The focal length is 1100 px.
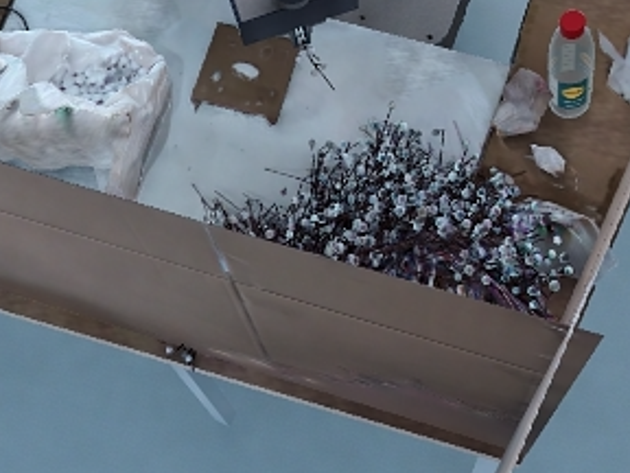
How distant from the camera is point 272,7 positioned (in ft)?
4.610

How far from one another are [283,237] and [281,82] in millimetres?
265

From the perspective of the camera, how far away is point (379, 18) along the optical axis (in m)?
2.181

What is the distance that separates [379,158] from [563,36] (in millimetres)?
311

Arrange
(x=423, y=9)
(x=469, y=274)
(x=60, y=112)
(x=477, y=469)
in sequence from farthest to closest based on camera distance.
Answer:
(x=423, y=9)
(x=477, y=469)
(x=60, y=112)
(x=469, y=274)

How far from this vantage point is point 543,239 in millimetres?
1498

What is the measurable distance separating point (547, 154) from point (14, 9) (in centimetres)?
91.2

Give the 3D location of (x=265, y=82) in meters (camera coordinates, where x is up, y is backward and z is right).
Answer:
(0.246, -1.774, -0.079)

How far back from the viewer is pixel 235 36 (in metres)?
1.809

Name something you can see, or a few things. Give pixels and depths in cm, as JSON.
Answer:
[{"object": "clear bottle", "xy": [569, 75], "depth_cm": 158.6}, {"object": "crumpled white paper", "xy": [620, 77], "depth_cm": 173.3}]

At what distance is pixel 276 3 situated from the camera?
1406 millimetres

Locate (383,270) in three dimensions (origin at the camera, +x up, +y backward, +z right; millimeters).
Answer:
(-46, -1481, 93)

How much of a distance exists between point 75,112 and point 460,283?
2.009 feet

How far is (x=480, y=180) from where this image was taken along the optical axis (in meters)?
1.629

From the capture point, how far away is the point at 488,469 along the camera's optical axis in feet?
5.972

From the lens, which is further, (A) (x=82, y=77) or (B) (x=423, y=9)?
(B) (x=423, y=9)

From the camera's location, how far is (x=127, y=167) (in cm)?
167.4
